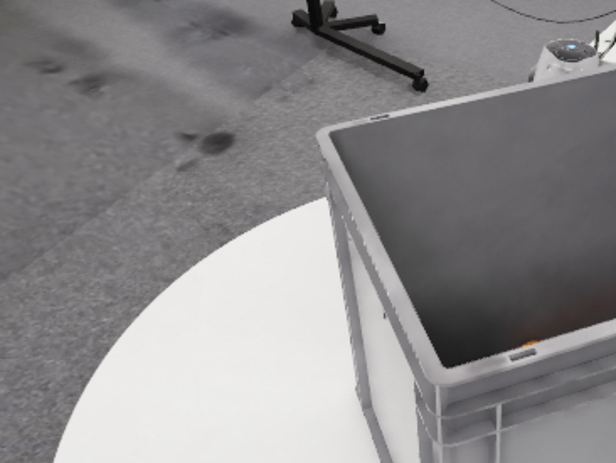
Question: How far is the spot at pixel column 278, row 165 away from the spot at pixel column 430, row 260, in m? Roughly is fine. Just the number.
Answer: 2.0

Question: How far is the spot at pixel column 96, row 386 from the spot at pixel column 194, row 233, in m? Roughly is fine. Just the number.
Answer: 1.5

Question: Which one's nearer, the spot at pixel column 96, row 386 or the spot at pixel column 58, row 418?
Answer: spot at pixel column 96, row 386

